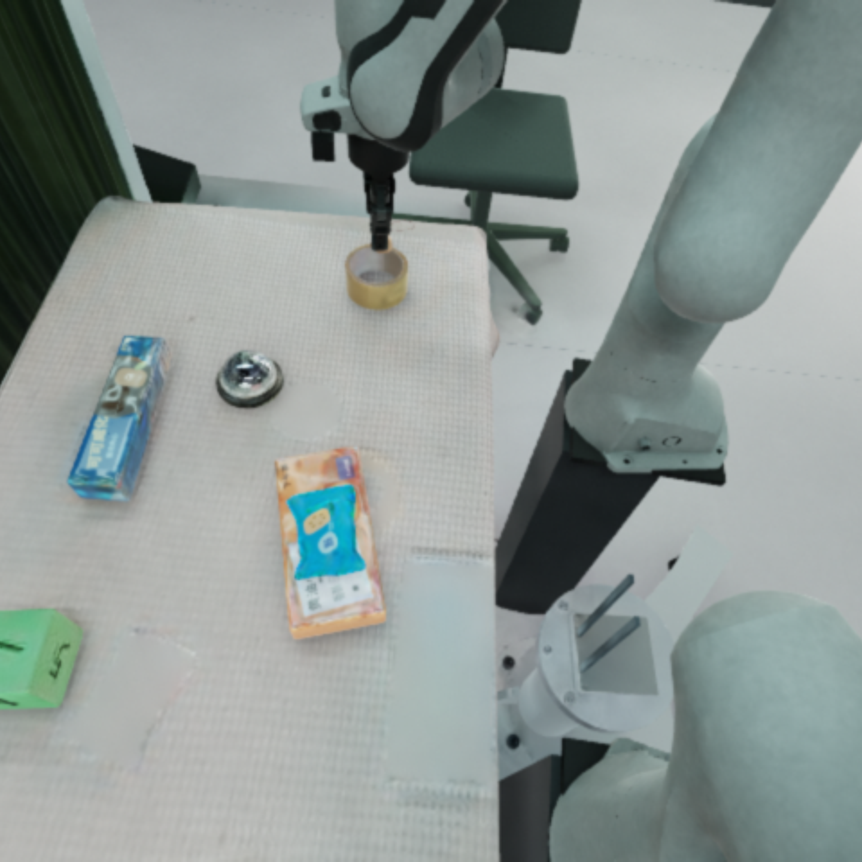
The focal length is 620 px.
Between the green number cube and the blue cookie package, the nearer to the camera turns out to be the green number cube.
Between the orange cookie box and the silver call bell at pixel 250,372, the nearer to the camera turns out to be the orange cookie box.
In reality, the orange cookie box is 0.098m wide.
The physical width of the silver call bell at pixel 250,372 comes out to 0.075m.
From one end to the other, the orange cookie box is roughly 0.208m.
